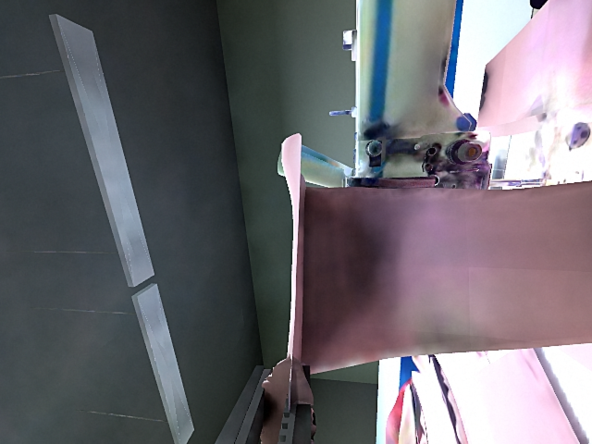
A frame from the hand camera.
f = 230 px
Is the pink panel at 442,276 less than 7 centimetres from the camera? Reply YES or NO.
NO

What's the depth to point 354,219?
20.4 centimetres

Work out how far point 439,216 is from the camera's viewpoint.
18.3 centimetres

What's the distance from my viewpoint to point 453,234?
17.8 centimetres

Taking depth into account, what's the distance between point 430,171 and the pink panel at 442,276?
11.9 centimetres

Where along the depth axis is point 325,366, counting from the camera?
19.4 centimetres

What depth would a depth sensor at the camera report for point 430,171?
23.6 centimetres

